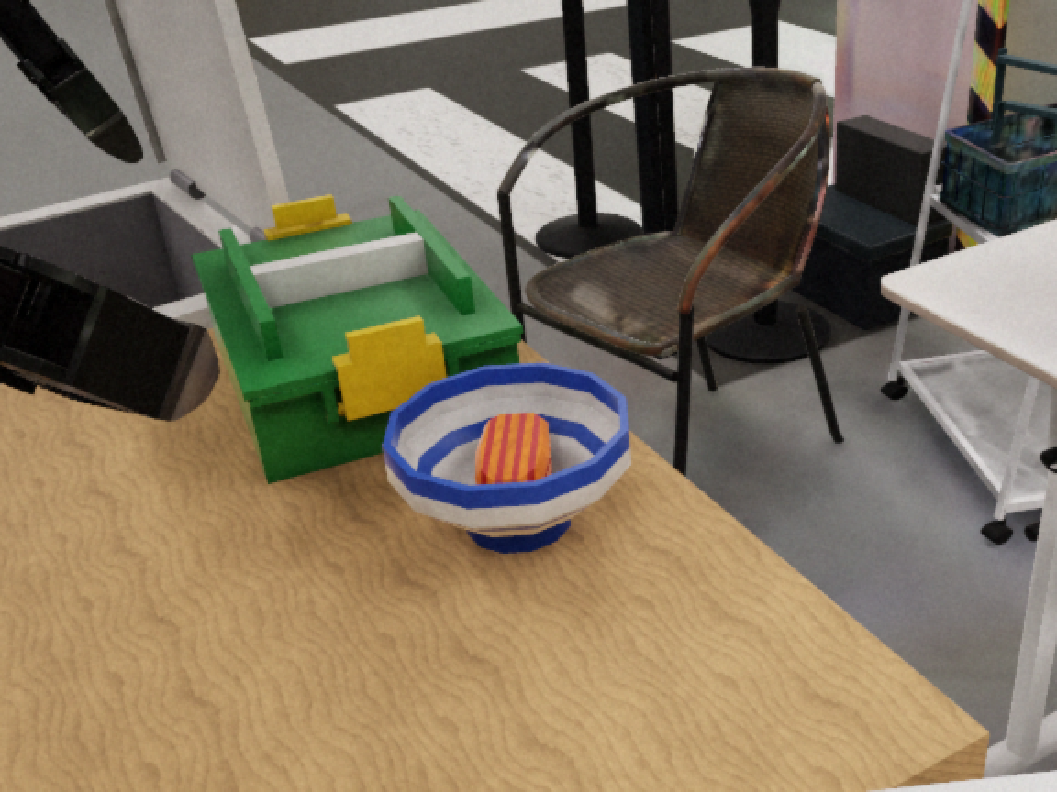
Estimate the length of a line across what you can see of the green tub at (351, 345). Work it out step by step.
Real size ≈ 14.3 cm
Edge pixels: (226, 366), (478, 275)
Apparent size = √((478 - 226)² + (366 - 275)²) = 268 px
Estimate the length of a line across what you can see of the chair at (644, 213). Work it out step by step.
Real size ≈ 51.0 cm
Edge pixels: (526, 144), (782, 295)
Apparent size = √((782 - 526)² + (295 - 144)²) = 297 px
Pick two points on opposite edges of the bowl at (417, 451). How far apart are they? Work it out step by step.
Real size ≈ 11.3 cm
Edge pixels: (385, 467), (629, 450)
Apparent size = √((629 - 385)² + (467 - 450)²) = 245 px
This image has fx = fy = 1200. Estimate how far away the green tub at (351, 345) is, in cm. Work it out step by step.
Depth = focal length × real size / apparent size = 1200 × 14.3 / 268 = 64.0 cm
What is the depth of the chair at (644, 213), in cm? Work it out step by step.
Depth = focal length × real size / apparent size = 1200 × 51.0 / 297 = 206.1 cm
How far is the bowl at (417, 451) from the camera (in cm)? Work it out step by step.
Depth = focal length × real size / apparent size = 1200 × 11.3 / 245 = 55.3 cm
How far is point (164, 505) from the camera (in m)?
0.635
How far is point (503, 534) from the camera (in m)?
0.563
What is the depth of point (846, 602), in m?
1.945
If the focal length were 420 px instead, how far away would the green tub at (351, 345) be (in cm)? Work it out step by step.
Depth = focal length × real size / apparent size = 420 × 14.3 / 268 = 22.4 cm
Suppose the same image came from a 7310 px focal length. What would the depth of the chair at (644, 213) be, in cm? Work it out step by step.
Depth = focal length × real size / apparent size = 7310 × 51.0 / 297 = 1255.3 cm
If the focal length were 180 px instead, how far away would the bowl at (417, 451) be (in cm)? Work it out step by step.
Depth = focal length × real size / apparent size = 180 × 11.3 / 245 = 8.3 cm
